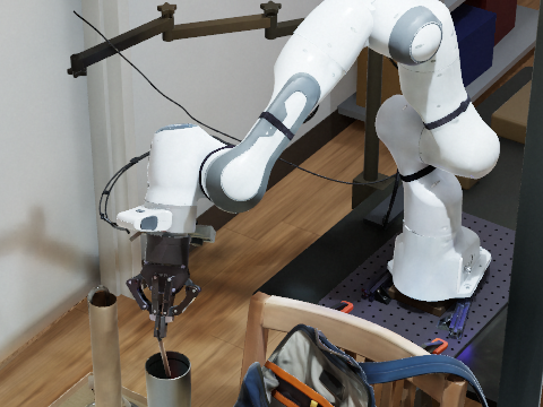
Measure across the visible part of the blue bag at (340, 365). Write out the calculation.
Actual size: about 38.5 cm
Endpoints: (252, 365), (464, 365)
Size in the image = 464 - 252 = 212 px
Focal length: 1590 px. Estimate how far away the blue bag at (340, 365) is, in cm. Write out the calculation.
Distance = focal length * actual size / size in the image = 1590 * 38.5 / 212 = 288.8 cm
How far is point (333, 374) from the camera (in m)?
2.94
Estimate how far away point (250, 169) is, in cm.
254.6
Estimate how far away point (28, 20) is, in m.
3.89
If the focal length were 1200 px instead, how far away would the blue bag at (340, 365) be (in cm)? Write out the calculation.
Distance = focal length * actual size / size in the image = 1200 * 38.5 / 212 = 217.9 cm
